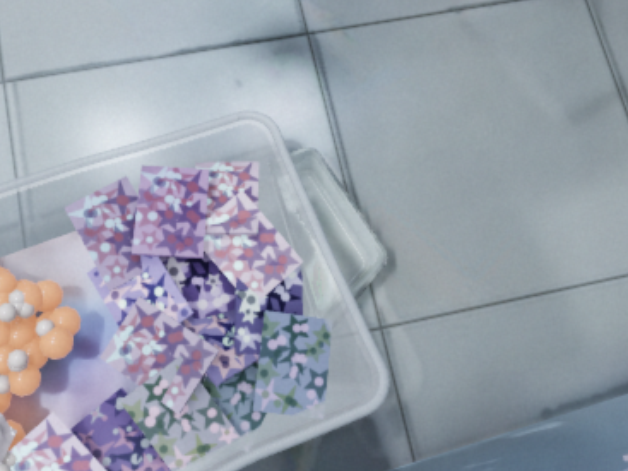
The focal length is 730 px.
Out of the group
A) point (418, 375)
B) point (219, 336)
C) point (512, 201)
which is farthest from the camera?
point (512, 201)

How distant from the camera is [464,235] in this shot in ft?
3.115

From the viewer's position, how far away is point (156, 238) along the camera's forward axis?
74.3 cm

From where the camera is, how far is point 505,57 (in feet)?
3.322

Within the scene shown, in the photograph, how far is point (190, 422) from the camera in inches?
28.48

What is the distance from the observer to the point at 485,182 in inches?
38.13

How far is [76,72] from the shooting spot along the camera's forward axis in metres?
0.937

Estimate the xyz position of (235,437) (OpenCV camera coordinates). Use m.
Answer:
(-0.079, 0.199, 0.733)

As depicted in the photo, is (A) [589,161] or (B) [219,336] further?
(A) [589,161]

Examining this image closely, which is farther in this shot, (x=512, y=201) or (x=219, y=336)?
(x=512, y=201)

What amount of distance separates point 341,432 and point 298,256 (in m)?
0.239

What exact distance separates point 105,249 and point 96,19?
0.377m

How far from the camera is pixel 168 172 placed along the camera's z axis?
77.1cm

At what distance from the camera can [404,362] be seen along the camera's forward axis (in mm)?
905

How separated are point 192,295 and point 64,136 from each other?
0.313 meters

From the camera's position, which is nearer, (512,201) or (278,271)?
(278,271)

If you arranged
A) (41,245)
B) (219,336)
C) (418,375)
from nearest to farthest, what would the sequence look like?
(219,336) < (41,245) < (418,375)

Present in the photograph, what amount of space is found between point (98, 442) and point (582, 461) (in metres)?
0.447

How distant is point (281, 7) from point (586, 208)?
1.604 feet

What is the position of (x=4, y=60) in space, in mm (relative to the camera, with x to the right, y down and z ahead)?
(-407, -229, 929)

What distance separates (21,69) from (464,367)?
2.235ft

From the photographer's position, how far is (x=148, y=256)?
29.61 inches

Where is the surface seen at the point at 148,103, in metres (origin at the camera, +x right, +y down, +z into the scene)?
(-0.218, -0.173, 0.939)
